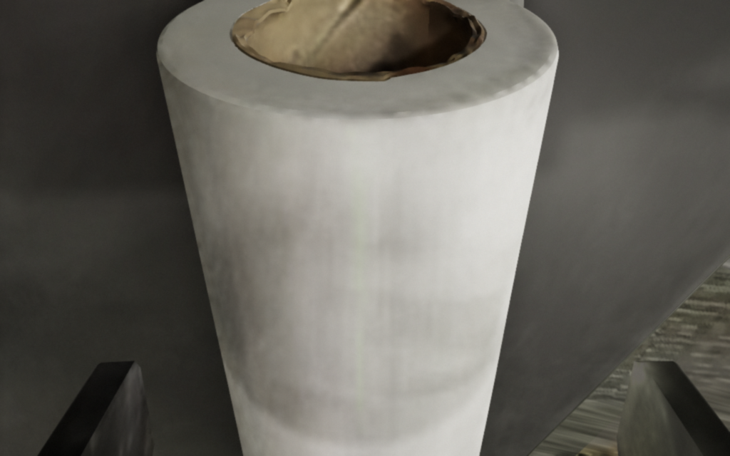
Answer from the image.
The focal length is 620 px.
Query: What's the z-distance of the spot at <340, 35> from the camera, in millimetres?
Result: Roughly 121mm from the viewpoint.
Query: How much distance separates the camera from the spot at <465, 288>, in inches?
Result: Roughly 4.0in from the viewpoint.
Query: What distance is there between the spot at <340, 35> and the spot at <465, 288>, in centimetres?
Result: Somewhere around 5.6cm.
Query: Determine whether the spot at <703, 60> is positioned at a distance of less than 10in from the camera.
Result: Yes.
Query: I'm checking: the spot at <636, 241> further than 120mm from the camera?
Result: Yes.
